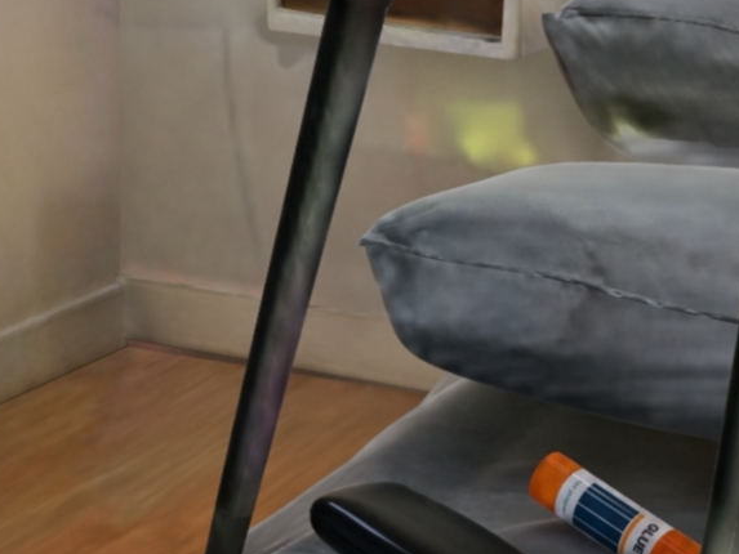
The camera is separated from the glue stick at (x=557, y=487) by 1.29 metres.
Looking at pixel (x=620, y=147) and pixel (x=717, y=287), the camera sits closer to pixel (x=717, y=287).
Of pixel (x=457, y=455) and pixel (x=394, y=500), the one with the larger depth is pixel (x=457, y=455).
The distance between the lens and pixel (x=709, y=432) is 1.38 metres.
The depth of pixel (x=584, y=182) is 1.41 metres.
